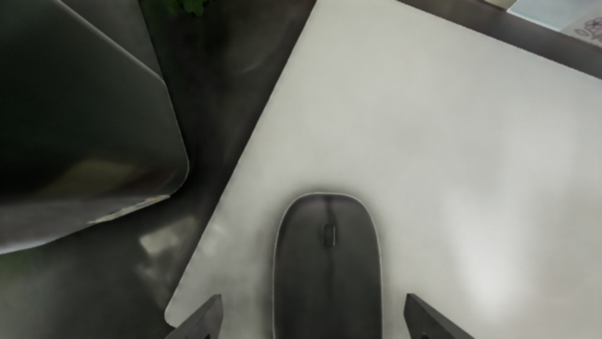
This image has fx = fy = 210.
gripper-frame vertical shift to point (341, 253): Up 2 cm
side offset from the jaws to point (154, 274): Left 11 cm
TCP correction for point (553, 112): Right 15 cm, up 9 cm
